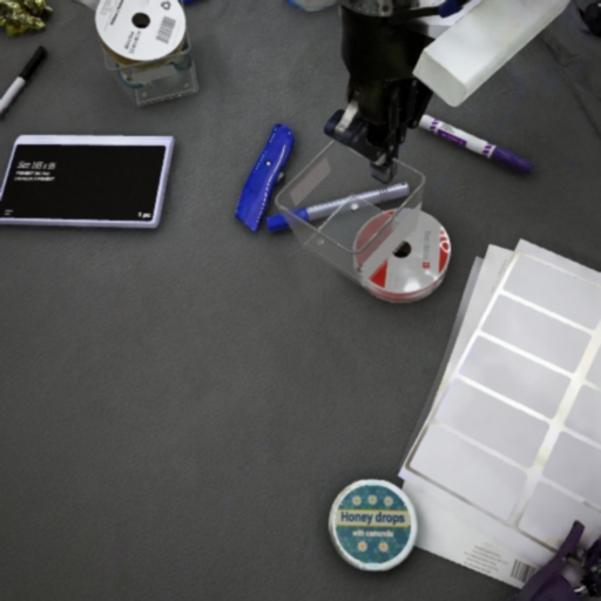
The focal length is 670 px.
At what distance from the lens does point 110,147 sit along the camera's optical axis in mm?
785

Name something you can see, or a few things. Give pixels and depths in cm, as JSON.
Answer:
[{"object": "clear plastic container", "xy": [365, 240], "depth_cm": 64.5}, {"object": "blue box cutter", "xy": [247, 209], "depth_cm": 74.2}]

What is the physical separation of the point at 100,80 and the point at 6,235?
0.769 feet

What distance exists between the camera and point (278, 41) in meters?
0.84

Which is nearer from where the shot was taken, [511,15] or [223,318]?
[511,15]

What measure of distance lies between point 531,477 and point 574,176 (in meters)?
0.33

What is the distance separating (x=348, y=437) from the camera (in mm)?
642

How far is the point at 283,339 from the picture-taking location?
0.69 meters

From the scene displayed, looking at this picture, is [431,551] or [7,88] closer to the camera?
[431,551]

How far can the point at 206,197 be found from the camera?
763mm

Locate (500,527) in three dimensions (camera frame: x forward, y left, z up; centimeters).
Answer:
(59.4, -17.7, -20.1)

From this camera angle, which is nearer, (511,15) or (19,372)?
(511,15)

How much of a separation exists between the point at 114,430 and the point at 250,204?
0.915ft

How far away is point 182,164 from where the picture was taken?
0.79 metres

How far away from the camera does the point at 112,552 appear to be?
624mm

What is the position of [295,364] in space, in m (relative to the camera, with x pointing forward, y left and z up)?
(0.677, 0.005, -0.065)

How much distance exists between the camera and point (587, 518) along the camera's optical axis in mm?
589

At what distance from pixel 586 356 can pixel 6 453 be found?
579mm
